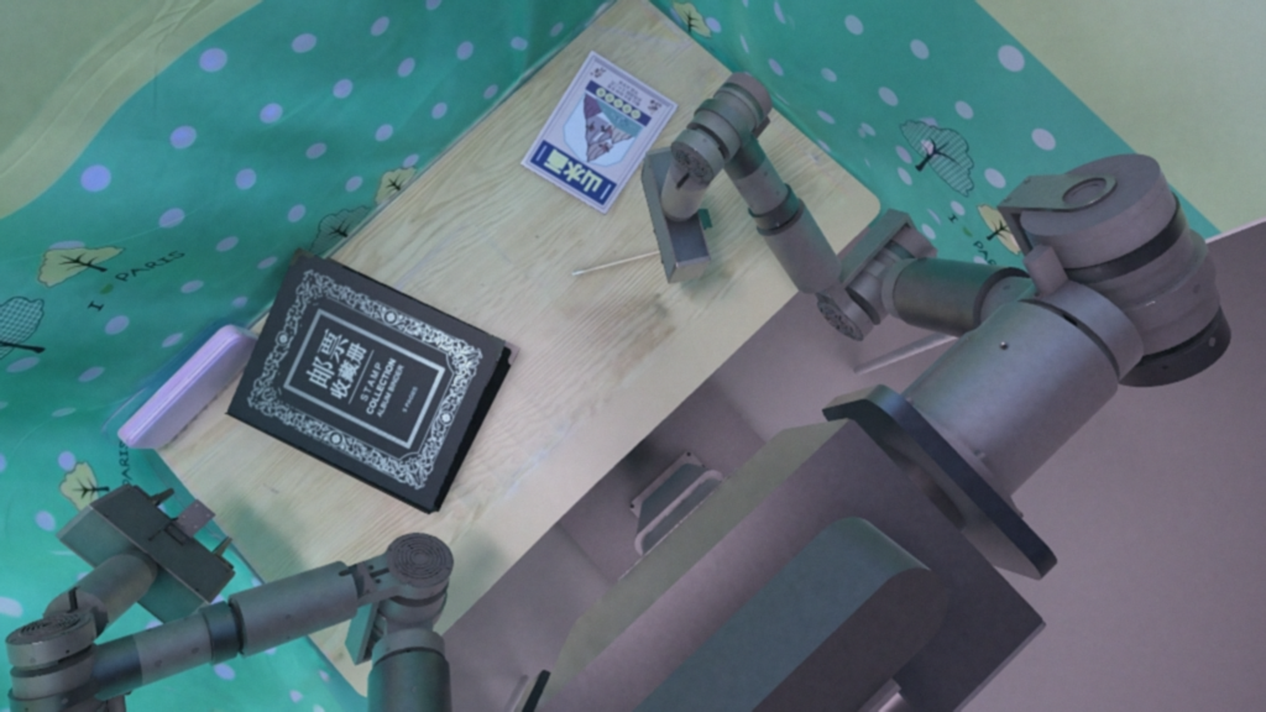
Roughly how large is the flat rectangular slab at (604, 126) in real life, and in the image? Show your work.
True size ≈ 20.5 cm
Edges: (564, 190), (635, 78)
Apparent size = √((635 - 564)² + (190 - 78)²) = 133 px
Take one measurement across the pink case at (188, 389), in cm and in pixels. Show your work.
True size ≈ 21.5 cm
Edges: (131, 447), (248, 330)
Apparent size = √((248 - 131)² + (447 - 330)²) = 165 px
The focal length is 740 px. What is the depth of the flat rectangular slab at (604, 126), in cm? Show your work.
Depth = focal length × true size / apparent size = 740 × 20.5 / 133 = 114.1 cm
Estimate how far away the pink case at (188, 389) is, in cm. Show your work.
Depth = focal length × true size / apparent size = 740 × 21.5 / 165 = 96.4 cm
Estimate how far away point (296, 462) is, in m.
1.056
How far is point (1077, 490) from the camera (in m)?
1.746
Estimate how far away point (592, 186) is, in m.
1.097
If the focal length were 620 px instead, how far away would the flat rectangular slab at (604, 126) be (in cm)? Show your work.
Depth = focal length × true size / apparent size = 620 × 20.5 / 133 = 95.6 cm
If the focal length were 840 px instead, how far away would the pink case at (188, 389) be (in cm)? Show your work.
Depth = focal length × true size / apparent size = 840 × 21.5 / 165 = 109.5 cm
